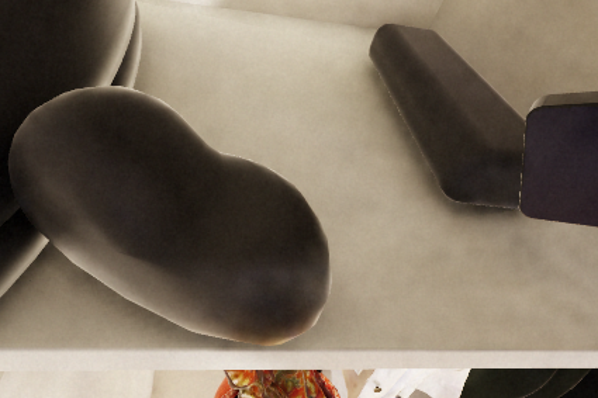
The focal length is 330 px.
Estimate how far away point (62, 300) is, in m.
0.100
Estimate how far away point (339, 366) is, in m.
0.112
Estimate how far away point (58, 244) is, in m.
0.092
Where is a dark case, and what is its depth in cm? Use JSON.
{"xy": [450, 139], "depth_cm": 15.1}
